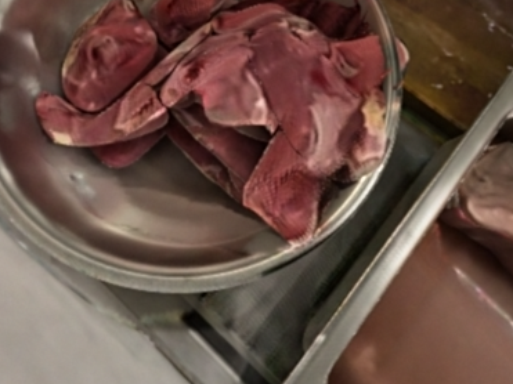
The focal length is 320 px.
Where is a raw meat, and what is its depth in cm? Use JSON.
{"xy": [296, 185], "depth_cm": 23.4}
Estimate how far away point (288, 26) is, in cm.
24.7
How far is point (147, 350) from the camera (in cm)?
23.9
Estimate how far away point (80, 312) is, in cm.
21.2
